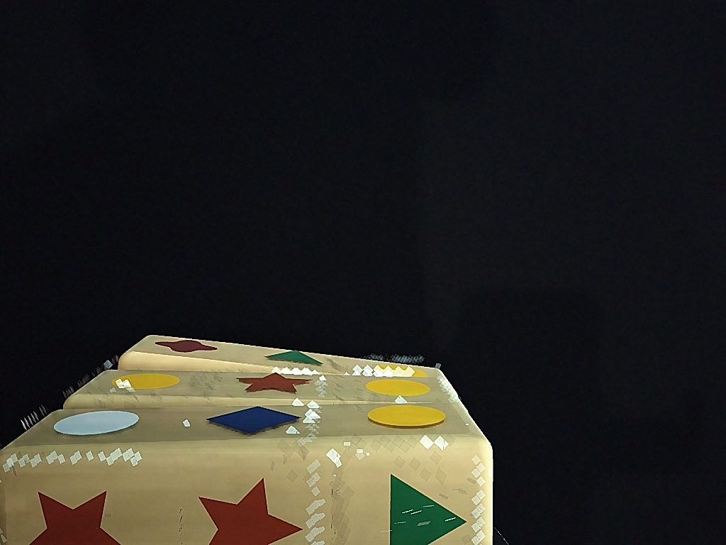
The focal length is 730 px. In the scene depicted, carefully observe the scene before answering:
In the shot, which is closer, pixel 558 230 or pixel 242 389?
pixel 242 389

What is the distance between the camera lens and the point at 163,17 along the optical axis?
0.15 meters

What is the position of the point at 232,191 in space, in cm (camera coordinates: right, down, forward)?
(-2.8, -1.7, 15.4)

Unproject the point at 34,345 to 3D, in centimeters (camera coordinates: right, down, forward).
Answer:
(-7.1, 1.6, 15.6)

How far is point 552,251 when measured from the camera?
6.27 inches

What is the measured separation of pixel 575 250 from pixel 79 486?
0.12 m

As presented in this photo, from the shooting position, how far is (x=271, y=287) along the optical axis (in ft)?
0.52

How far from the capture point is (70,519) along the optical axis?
81 mm

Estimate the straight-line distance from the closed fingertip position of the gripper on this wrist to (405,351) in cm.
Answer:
6.4

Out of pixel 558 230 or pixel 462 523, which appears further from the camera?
pixel 558 230

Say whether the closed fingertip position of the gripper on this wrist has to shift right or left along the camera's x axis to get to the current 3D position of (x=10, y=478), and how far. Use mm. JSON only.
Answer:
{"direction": "left", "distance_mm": 25}

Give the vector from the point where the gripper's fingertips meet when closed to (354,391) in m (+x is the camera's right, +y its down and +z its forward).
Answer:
(0.013, -0.023, 0.002)

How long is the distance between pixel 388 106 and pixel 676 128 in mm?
63

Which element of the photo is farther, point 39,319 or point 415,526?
point 39,319

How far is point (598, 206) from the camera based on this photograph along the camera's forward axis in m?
0.16

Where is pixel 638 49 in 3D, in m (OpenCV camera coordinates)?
(0.059, -0.048, 0.155)

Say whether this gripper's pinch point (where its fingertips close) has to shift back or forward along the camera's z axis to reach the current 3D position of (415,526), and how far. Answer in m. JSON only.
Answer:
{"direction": "back", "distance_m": 0.022}

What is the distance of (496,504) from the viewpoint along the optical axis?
0.17 meters

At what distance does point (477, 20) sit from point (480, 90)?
1.4cm

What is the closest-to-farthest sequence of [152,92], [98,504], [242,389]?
[98,504] → [242,389] → [152,92]

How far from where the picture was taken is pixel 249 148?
153 mm

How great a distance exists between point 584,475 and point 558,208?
61mm

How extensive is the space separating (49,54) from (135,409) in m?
0.09

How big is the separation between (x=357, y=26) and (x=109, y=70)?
5.2cm

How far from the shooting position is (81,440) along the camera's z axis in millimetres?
84

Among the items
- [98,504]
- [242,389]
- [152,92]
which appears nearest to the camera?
[98,504]

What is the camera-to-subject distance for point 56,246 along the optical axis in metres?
0.15
